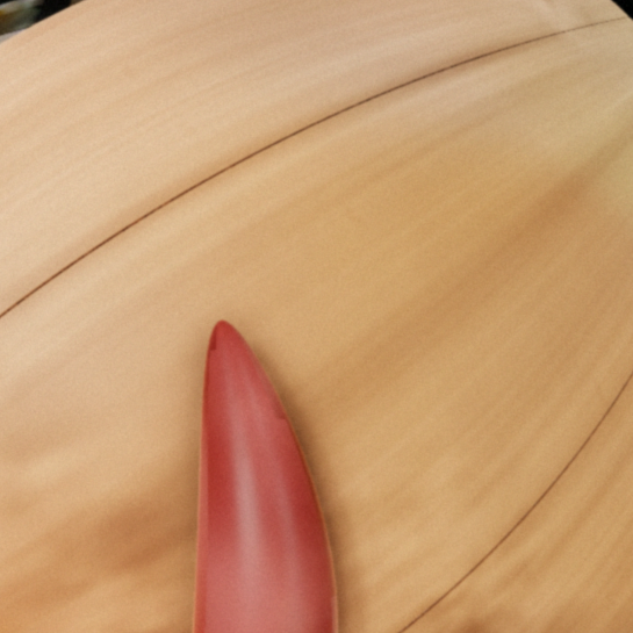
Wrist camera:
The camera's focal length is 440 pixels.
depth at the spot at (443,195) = 16 cm
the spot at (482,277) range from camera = 15 cm
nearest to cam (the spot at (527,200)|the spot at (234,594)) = the spot at (234,594)
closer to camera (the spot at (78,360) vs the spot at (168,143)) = the spot at (78,360)
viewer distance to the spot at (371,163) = 16 cm
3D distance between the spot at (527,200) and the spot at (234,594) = 18 cm
